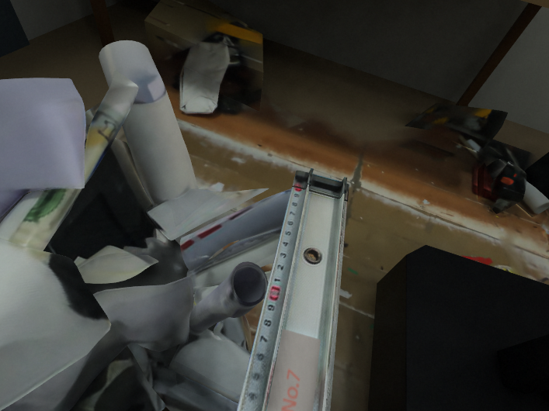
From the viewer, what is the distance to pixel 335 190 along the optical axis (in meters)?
0.27

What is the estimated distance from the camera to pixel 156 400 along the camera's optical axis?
44.5 cm

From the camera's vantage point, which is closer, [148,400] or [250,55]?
[148,400]

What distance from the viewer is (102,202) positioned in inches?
27.69

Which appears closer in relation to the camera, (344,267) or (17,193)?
(17,193)

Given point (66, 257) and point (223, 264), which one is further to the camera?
point (223, 264)

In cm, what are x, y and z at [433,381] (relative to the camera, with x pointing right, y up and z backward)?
(36.4, -40.1, -70.6)

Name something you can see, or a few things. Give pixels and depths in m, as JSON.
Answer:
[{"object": "long silver metal ruler", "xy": [304, 246], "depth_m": 0.233}, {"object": "loose paper", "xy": [102, 274], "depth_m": 0.544}]

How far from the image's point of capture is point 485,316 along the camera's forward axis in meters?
0.83

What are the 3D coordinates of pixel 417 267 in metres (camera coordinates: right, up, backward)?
(0.413, -0.178, -0.891)

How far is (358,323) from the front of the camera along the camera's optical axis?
1.02 m

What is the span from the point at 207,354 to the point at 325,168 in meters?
1.10

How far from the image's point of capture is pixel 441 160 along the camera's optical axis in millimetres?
1643

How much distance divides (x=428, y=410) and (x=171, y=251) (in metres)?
0.67

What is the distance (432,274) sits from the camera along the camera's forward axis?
88.3 cm

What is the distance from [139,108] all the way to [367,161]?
3.693ft

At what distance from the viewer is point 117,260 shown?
606 mm

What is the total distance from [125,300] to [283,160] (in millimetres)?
1122
